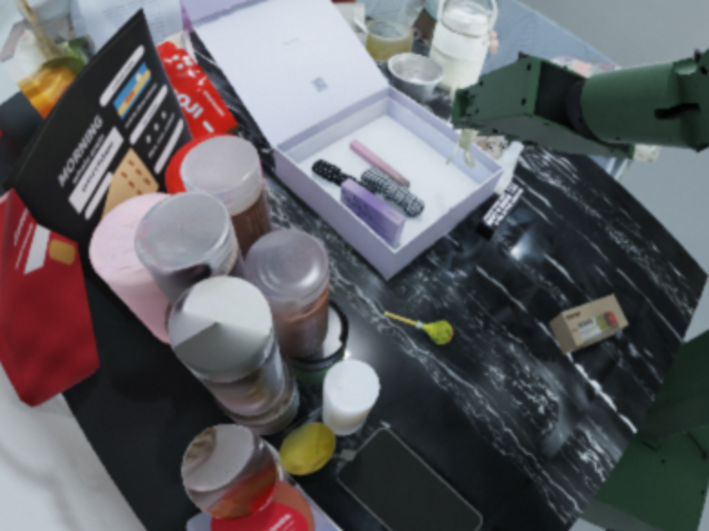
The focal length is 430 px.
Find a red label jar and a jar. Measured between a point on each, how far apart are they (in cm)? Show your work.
Red label jar: at (294, 526), depth ~ 35.0 cm
Jar: at (198, 249), depth ~ 24.9 cm
Difference across the image ~ 23.0 cm
Depth difference = 35.0 - 24.9 = 10.1 cm
Straight-line distance = sqrt(difference across the image**2 + depth difference**2) = sqrt(23.0**2 + 10.1**2) = 25.1 cm
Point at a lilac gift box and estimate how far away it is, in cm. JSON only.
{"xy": [300, 66], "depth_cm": 53.3}
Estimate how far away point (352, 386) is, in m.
0.332
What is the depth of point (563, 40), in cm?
65.3
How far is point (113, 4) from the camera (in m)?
0.463
